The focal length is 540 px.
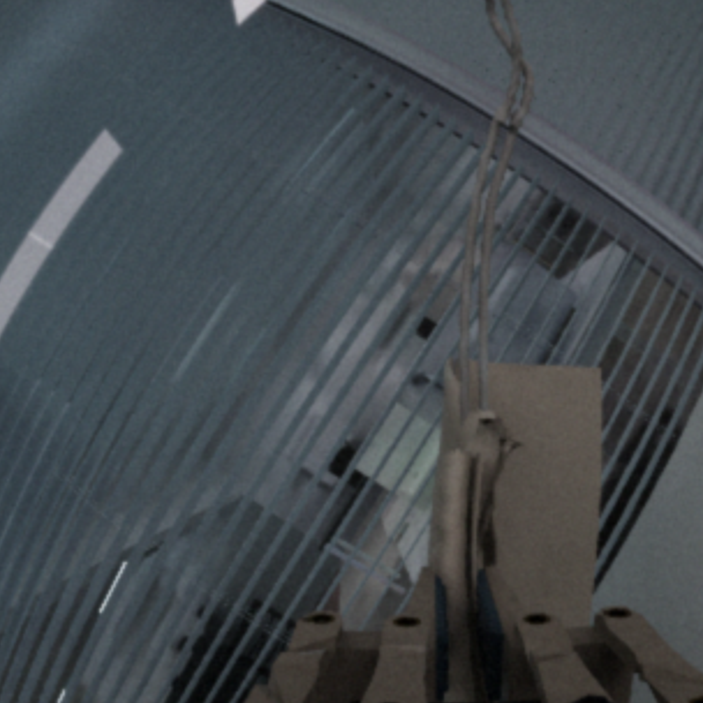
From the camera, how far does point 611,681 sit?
0.09 m

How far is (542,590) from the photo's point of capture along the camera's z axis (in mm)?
303

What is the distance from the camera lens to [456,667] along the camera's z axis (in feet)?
0.47

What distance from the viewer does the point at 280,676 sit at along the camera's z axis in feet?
0.26

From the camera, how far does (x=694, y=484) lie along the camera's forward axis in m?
0.41

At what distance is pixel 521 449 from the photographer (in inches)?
13.23

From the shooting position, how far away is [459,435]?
0.22 meters

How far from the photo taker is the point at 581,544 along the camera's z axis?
0.31m

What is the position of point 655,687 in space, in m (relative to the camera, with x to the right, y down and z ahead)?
(0.047, 0.054, 0.065)

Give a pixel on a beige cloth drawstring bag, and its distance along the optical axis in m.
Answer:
(544,475), 0.328 m

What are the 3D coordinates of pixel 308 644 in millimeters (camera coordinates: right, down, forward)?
(-10, 57, 96)

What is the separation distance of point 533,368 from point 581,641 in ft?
0.91
